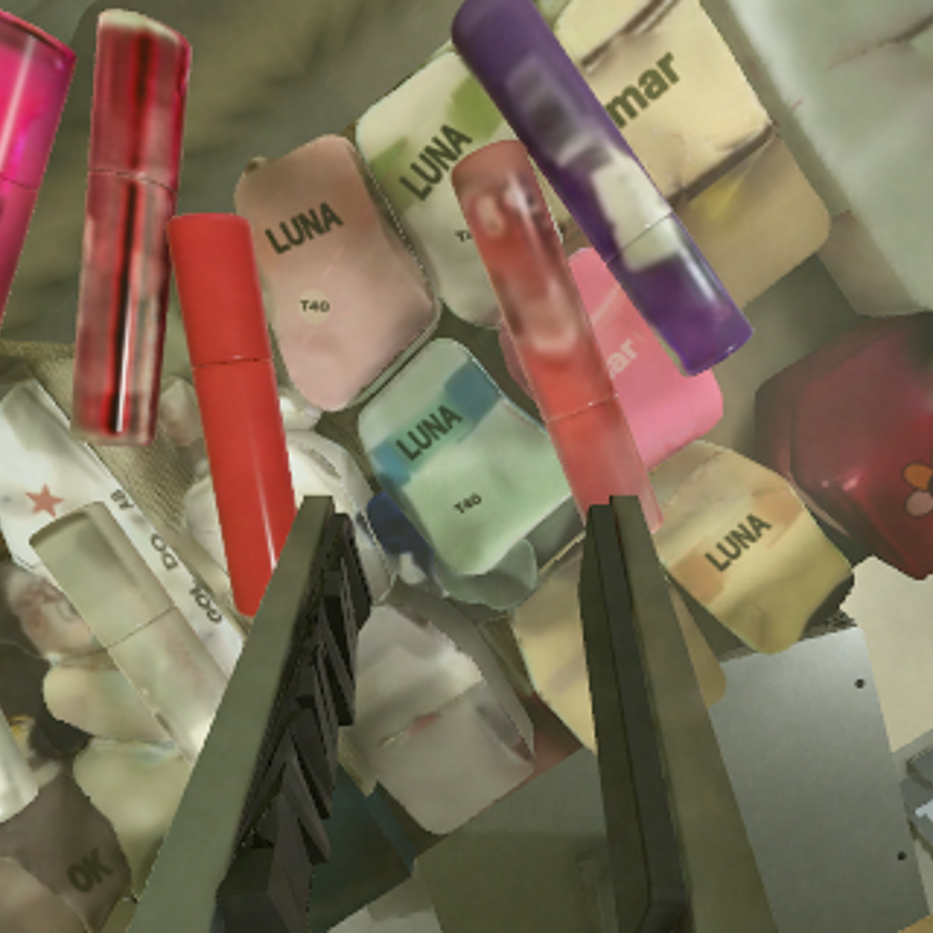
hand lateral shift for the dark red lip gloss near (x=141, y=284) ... left 7 cm
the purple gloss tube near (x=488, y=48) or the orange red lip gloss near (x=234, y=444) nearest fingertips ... the orange red lip gloss
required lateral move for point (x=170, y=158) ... left
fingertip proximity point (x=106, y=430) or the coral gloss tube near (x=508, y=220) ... the coral gloss tube near (x=508, y=220)
